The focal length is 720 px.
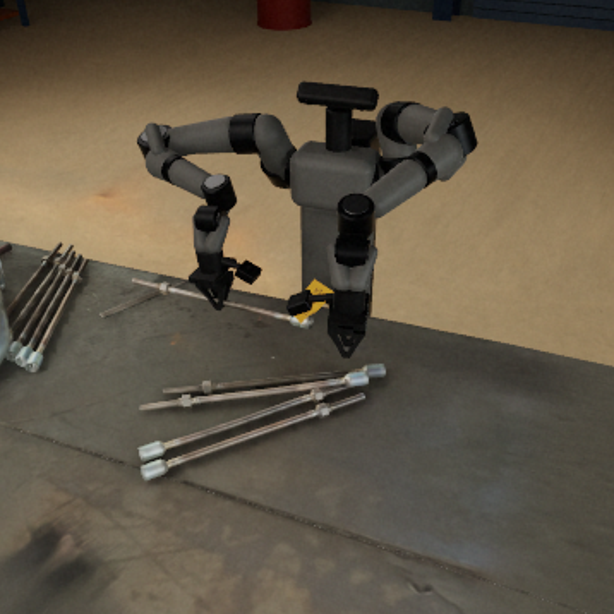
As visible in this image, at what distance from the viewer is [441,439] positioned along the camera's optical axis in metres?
1.308

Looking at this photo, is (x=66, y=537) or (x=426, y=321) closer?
(x=66, y=537)

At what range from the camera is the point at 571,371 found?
147.0 cm

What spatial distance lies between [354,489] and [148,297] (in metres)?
0.753

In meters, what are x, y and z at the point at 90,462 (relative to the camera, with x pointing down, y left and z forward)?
(0.279, 0.390, 1.268)

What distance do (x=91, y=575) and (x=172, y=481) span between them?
0.705ft

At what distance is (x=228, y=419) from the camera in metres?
1.359

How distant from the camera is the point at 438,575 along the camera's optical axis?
42.03 inches

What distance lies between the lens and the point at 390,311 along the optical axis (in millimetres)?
3287

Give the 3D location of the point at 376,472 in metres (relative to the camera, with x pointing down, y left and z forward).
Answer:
(0.290, -0.121, 1.243)

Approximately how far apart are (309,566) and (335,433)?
0.980 feet

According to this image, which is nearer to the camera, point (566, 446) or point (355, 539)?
point (355, 539)

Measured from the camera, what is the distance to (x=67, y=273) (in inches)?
69.76

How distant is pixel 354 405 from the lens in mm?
1388

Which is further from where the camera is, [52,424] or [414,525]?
[52,424]

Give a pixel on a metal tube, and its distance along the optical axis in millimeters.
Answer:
(302, 319), 1486 millimeters

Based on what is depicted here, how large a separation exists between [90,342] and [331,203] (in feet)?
2.057

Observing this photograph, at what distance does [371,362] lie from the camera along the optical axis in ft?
4.919
